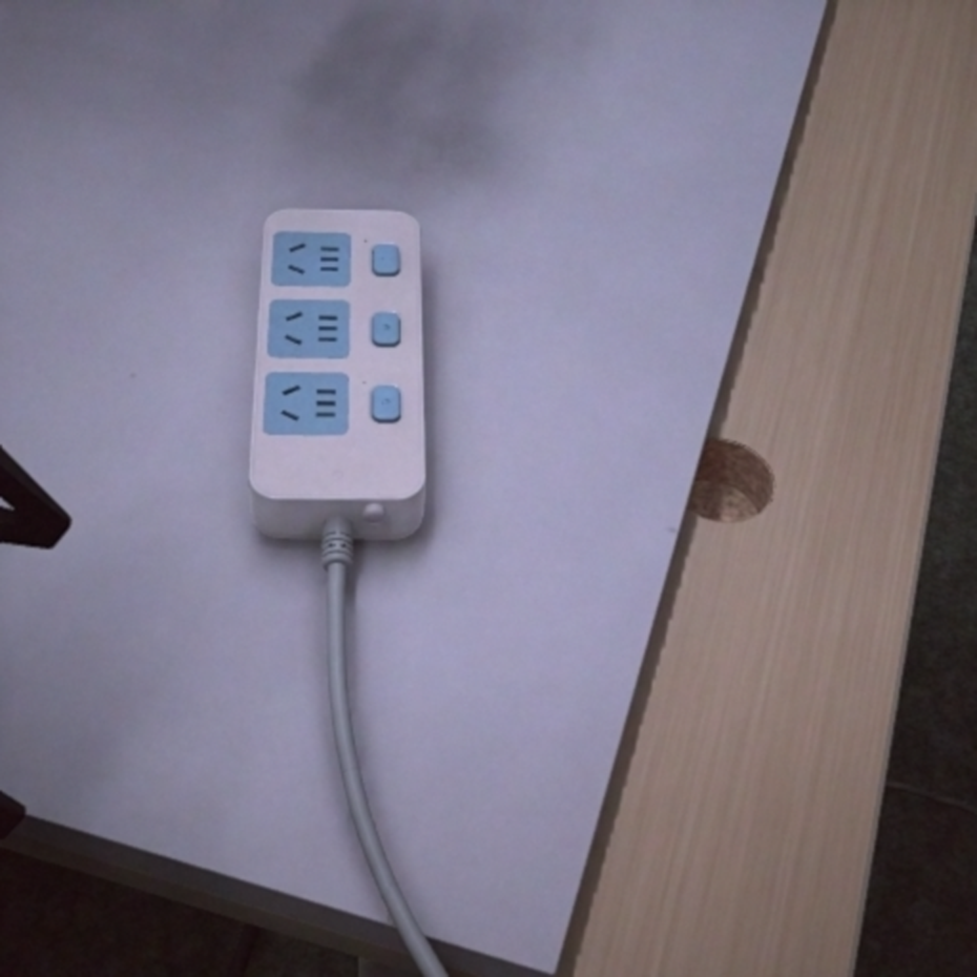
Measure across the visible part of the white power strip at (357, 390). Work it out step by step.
Physical span ≈ 6.9 cm
Edge pixels: (254, 390), (423, 390)
Span in the image = 423 - 254 = 169 px
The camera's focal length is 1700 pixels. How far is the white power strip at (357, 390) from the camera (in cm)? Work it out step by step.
Depth = focal length · physical span / span in the image = 1700 · 6.9 / 169 = 69.4 cm
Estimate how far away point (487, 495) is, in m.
0.70
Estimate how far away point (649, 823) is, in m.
0.64
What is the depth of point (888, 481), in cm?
74.8
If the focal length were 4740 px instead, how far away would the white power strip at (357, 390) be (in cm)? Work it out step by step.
Depth = focal length · physical span / span in the image = 4740 · 6.9 / 169 = 193.5 cm
